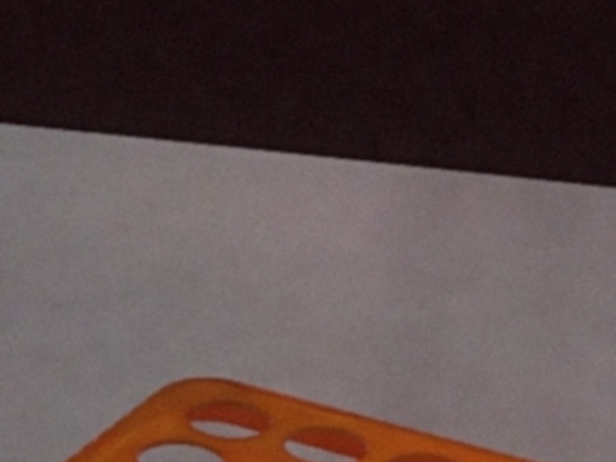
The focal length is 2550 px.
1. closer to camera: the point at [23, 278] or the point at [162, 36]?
the point at [23, 278]
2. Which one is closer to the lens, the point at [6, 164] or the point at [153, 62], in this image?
the point at [6, 164]
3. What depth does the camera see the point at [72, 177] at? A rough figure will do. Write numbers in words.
seventy-eight centimetres
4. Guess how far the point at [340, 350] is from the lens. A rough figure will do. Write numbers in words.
sixty-eight centimetres
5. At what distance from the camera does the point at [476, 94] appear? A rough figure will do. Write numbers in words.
one hundred seventy-nine centimetres
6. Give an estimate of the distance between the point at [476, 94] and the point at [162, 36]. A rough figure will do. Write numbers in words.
twenty-two centimetres
